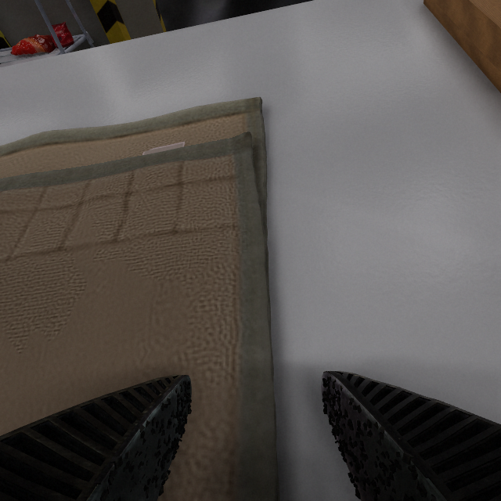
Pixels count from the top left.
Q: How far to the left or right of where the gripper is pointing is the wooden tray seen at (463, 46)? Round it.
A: right by 15 centimetres
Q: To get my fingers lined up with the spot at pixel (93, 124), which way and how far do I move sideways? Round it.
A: left by 13 centimetres
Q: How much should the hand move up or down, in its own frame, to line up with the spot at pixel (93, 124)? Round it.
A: up by 12 centimetres
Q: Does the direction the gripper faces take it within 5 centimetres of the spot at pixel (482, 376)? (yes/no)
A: no
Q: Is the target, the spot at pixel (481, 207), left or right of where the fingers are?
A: right
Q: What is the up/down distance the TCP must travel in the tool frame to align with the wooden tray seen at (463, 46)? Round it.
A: up by 16 centimetres
